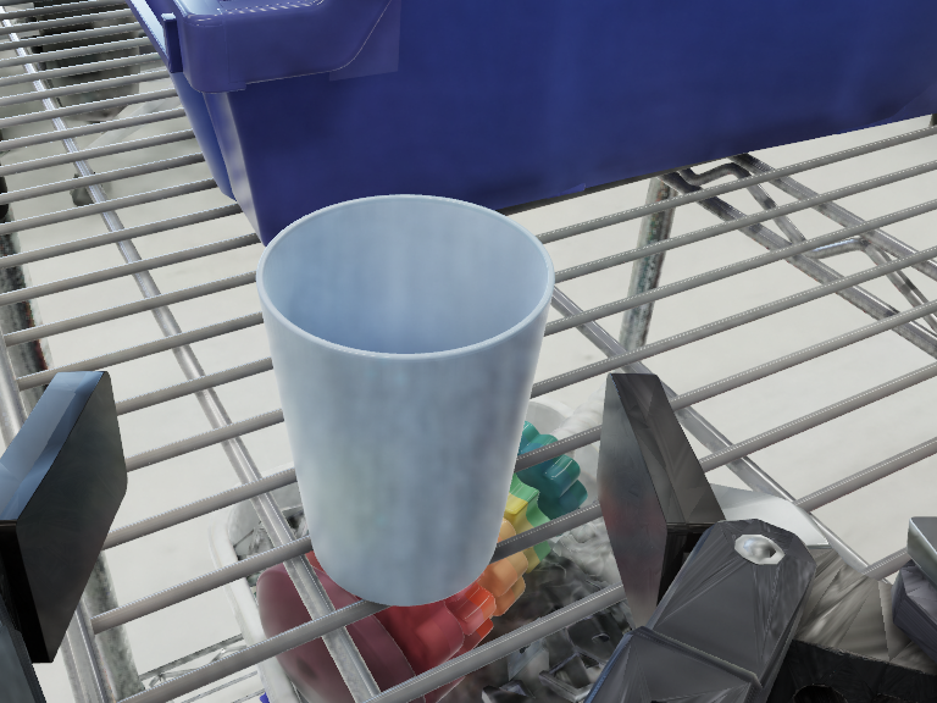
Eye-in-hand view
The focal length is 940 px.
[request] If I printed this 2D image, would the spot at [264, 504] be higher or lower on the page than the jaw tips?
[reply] lower
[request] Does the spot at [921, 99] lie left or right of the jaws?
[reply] right
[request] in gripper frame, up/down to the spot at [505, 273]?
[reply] up: 0.4 inches
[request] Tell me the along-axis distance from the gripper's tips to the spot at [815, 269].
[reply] approx. 6.8 inches
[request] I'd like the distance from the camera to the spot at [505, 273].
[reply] approx. 6.8 inches
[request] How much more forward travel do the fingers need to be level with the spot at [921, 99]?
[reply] approx. 9.1 inches
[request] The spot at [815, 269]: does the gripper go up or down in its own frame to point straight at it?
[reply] down
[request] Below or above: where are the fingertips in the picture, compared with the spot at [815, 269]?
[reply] below
